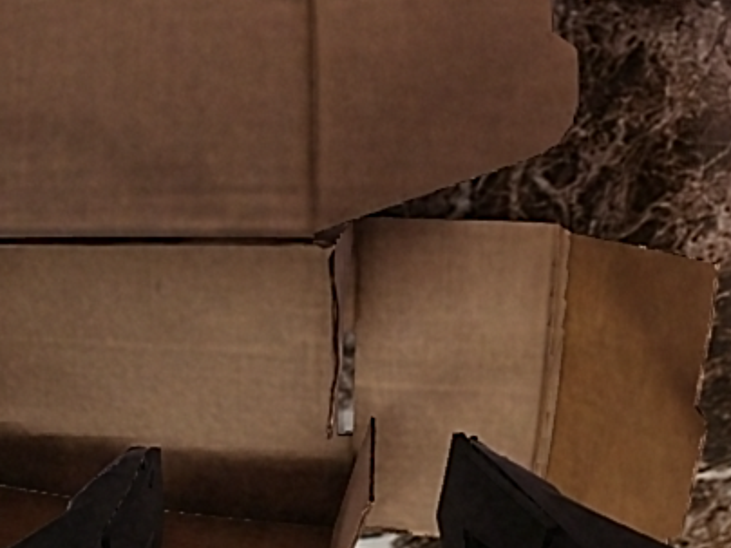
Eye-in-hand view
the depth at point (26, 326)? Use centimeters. approximately 17.7 centimeters
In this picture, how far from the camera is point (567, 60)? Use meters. approximately 0.090 meters
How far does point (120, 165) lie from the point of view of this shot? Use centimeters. approximately 11.8 centimeters
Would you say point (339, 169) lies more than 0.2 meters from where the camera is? no
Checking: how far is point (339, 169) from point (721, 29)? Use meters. approximately 0.117 meters
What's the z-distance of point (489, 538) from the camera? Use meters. approximately 0.080 meters
